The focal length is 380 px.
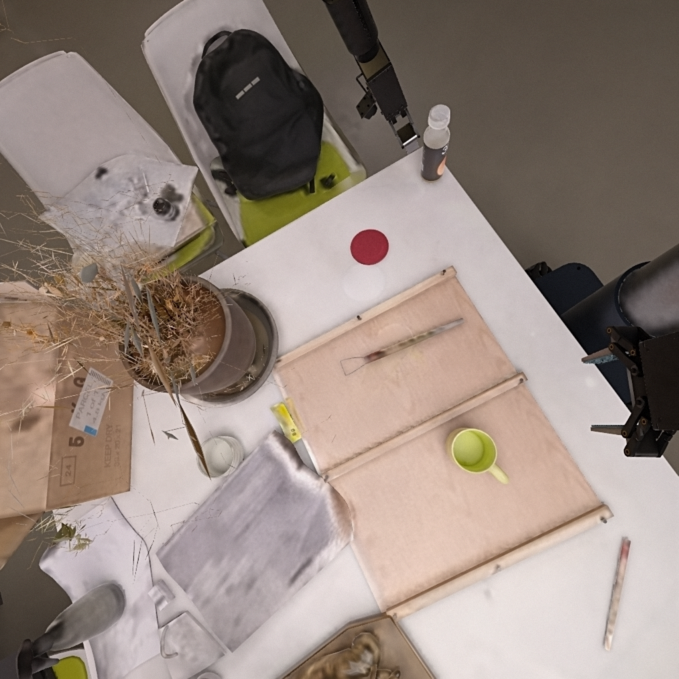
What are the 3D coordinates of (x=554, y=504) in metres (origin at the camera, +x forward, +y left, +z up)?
(0.725, -0.410, -0.315)

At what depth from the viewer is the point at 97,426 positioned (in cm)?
78.7

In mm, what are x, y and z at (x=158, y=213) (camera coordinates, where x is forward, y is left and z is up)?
(1269, 608, 421)

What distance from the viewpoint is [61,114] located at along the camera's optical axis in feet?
3.920

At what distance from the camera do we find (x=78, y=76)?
114.1 centimetres

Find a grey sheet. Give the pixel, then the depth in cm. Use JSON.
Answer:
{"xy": [278, 514], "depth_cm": 78.6}

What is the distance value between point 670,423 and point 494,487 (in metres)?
0.432

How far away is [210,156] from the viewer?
1.327m

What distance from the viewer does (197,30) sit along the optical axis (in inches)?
43.68

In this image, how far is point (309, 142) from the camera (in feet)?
3.915

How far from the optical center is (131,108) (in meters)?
1.229

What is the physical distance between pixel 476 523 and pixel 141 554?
70.8 centimetres

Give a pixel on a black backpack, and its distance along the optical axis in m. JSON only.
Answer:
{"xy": [261, 153], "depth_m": 1.189}

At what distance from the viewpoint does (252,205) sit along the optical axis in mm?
1308

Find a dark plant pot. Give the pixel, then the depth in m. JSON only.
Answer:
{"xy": [205, 339], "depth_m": 0.707}

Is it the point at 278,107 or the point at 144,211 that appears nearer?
the point at 278,107

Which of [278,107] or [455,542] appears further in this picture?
[278,107]

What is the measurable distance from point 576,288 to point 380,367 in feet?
2.852

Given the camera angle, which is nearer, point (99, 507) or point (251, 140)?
point (99, 507)

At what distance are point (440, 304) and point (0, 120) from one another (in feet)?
4.609
